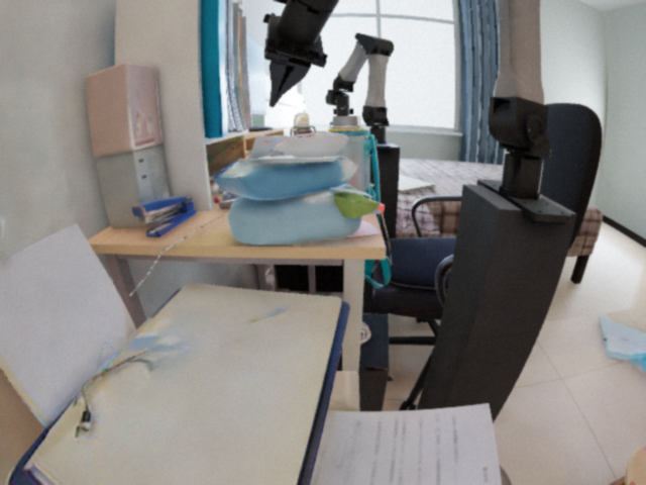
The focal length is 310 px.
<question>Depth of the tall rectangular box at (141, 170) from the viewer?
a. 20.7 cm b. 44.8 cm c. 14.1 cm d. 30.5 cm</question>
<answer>b.</answer>
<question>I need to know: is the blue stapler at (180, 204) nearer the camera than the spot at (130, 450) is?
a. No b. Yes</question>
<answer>a.</answer>
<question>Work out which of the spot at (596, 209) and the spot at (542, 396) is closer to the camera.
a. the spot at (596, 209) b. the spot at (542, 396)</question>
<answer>b.</answer>
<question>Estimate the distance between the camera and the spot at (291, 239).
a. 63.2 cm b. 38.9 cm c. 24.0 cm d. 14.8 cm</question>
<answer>b.</answer>
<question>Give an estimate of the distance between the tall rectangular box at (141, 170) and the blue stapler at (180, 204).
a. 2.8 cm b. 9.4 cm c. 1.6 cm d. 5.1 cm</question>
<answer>b.</answer>
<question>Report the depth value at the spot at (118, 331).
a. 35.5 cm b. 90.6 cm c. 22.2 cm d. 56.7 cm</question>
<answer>a.</answer>
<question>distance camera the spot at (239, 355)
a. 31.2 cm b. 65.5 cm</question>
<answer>a.</answer>
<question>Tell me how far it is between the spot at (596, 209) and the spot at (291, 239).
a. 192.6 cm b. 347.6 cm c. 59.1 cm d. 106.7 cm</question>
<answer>a.</answer>
